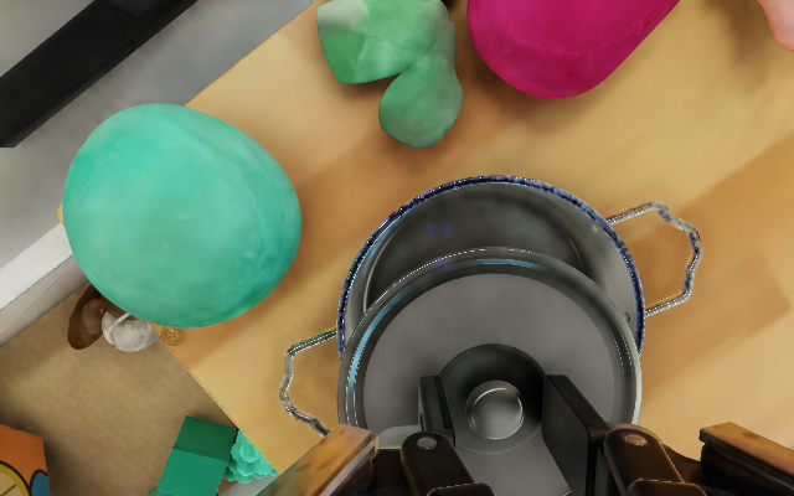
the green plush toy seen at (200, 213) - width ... 6 centimeters.
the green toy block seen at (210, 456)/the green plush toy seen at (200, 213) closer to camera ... The green plush toy.
